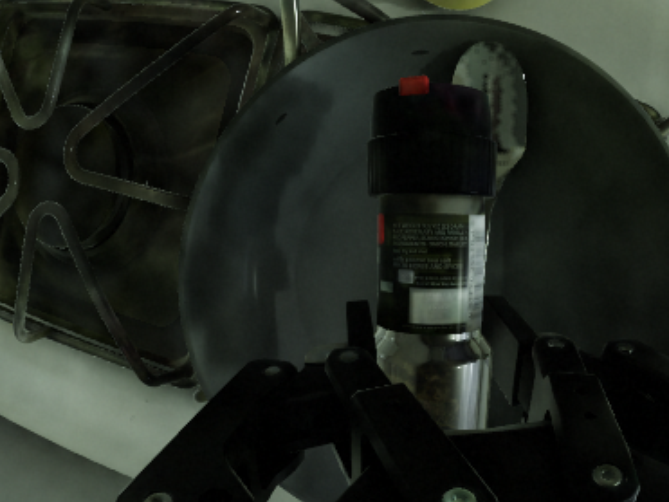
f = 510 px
Estimate the left/right move needed to align the gripper with the stove burner grate at pixel 273,22. (in inches)
left 2.4 inches

which way in the cam pic up or down so the jaws face the stove burner grate at pixel 273,22
up

